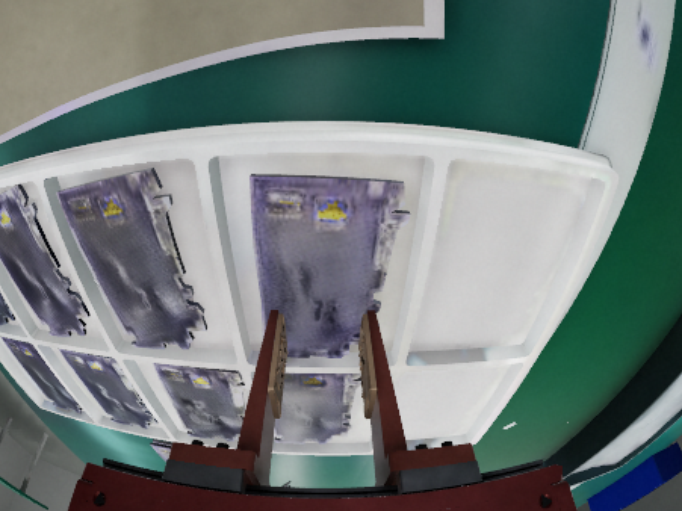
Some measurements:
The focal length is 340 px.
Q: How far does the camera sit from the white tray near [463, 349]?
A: 7 inches
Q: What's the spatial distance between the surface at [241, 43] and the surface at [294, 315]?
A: 4 inches
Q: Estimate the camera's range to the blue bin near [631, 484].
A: 21 inches
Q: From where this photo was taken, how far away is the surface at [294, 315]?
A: 6 inches
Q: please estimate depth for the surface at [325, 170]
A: 4 inches
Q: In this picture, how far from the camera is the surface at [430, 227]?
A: 5 inches
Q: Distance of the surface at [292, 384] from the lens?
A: 7 inches
